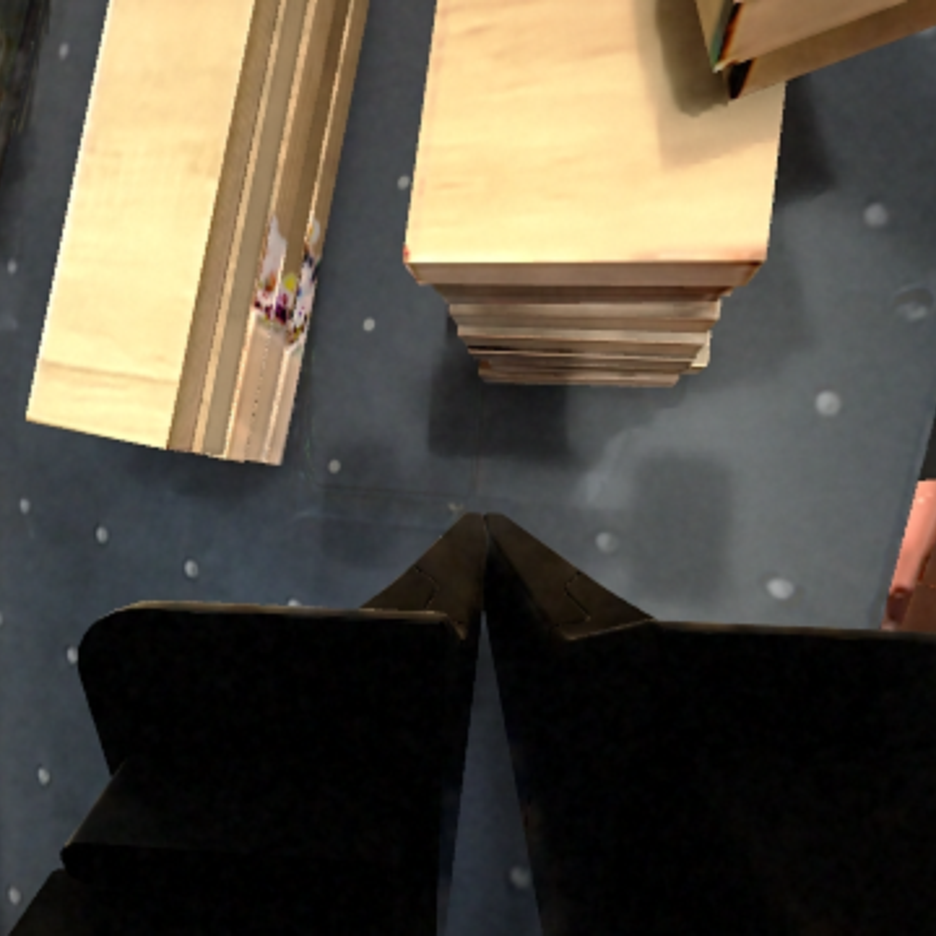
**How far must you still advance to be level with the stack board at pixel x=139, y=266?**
13.9 cm.

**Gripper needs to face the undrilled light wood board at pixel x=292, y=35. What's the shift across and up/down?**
Left 8.9 cm, then up 16.6 cm.

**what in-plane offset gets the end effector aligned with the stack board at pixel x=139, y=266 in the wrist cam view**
Left 15.4 cm, then up 6.0 cm.

